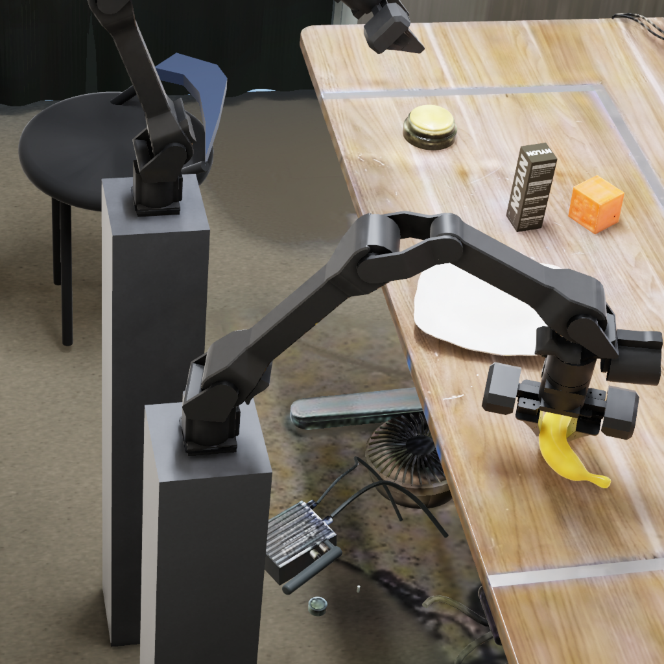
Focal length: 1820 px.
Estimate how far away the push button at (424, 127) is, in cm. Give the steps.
Real span ≈ 8.5 cm
Edges: (403, 127), (457, 127)
Span in the image = 457 - 403 = 54 px
Distance = focal length * real span / span in the image = 1820 * 8.5 / 54 = 286.5 cm
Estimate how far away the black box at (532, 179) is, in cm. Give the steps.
Real span ≈ 13.6 cm
Edges: (522, 231), (541, 142)
Span in the image = sqrt((541 - 522)^2 + (231 - 142)^2) = 91 px
Distance = focal length * real span / span in the image = 1820 * 13.6 / 91 = 272.0 cm
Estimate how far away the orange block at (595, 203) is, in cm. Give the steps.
Real span ≈ 7.4 cm
Edges: (581, 225), (609, 183)
Span in the image = sqrt((609 - 581)^2 + (225 - 183)^2) = 50 px
Distance = focal length * real span / span in the image = 1820 * 7.4 / 50 = 269.4 cm
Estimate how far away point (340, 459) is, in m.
3.56
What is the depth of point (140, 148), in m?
2.60
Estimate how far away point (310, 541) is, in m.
2.85
